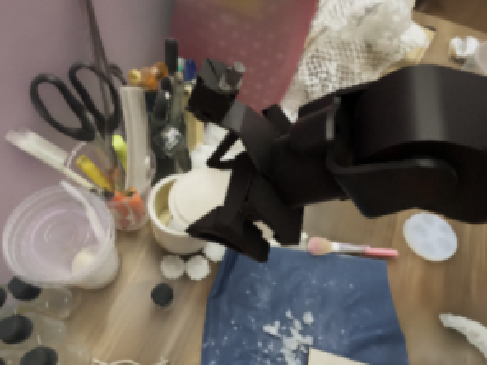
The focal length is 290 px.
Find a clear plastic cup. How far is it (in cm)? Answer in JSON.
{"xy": [66, 232], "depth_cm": 26.6}
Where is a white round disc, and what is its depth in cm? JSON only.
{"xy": [430, 237], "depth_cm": 39.7}
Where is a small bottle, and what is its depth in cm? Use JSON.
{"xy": [58, 306], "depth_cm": 30.9}
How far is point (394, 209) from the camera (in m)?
0.179
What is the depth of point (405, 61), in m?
0.389
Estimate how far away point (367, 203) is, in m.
0.179
